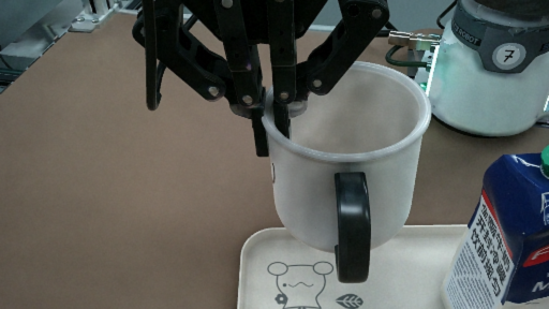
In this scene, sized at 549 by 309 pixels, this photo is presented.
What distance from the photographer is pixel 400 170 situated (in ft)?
0.889

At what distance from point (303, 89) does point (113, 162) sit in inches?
16.51

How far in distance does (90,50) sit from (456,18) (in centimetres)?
56.8

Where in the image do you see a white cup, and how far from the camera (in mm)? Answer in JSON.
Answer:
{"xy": [379, 127], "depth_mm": 337}

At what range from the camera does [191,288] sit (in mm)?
492

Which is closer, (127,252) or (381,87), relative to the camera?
(381,87)

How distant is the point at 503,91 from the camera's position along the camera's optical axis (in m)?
0.594

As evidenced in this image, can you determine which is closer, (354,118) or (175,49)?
(175,49)

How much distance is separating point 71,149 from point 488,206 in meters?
0.508

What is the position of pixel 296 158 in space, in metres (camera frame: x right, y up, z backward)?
(0.012, -0.002, -0.267)

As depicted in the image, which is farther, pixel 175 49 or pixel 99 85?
pixel 99 85

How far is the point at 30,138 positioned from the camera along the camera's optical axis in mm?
668

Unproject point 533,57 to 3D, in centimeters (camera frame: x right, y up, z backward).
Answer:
(29.0, 10.9, -56.4)

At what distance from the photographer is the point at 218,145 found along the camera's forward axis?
64.7cm

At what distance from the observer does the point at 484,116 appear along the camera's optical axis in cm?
61.6

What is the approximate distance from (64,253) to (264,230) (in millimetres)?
211

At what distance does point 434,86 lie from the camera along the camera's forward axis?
649mm

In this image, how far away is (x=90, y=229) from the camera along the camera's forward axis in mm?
551
